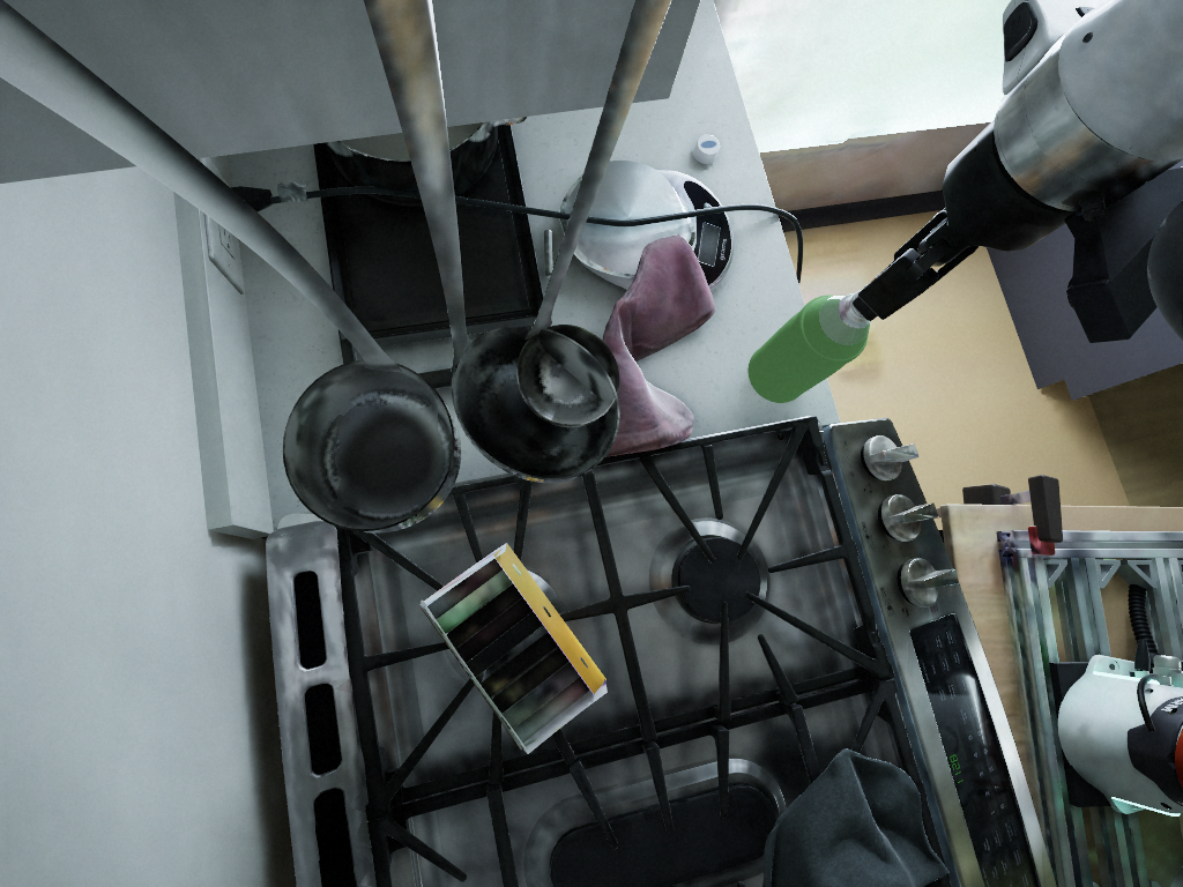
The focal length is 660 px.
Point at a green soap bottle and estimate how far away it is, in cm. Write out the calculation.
Position in the image: (776, 375)
Edge pixels: (792, 317), (831, 374)
Span in pixels = √((831 - 792)² + (374 - 317)²) = 69 px
Physical span ≈ 6.8 cm
Distance = focal length · physical span / span in pixels = 660 · 6.8 / 69 = 65.0 cm
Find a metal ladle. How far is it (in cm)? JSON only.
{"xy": [493, 415], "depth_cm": 32.7}
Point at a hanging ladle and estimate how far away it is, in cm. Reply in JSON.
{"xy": [367, 432], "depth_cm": 32.0}
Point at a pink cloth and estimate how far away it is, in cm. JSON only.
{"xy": [682, 291], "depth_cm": 72.9}
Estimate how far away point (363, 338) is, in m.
0.242
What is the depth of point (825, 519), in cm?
73.2
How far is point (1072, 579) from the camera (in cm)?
89.3
